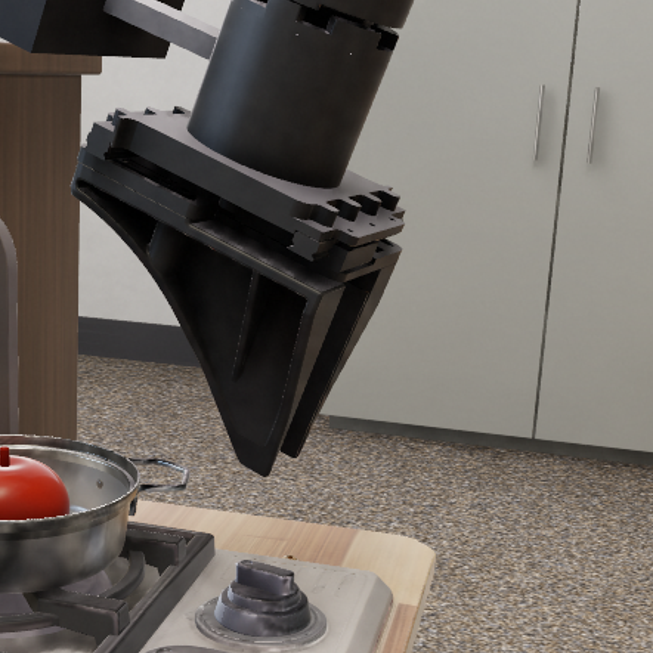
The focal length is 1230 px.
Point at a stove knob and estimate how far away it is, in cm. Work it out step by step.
Pixel: (254, 591)
Edge pixels: (222, 591), (311, 613)
Apparent size = sqrt((311 - 222)^2 + (613 - 591)^2) = 92 px
Actual size: about 3.4 cm
Distance from the camera = focal length * actual size / apparent size = 1230 * 3.4 / 92 = 45.5 cm
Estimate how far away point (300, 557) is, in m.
0.556
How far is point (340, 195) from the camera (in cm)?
41.1
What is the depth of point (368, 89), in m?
0.401
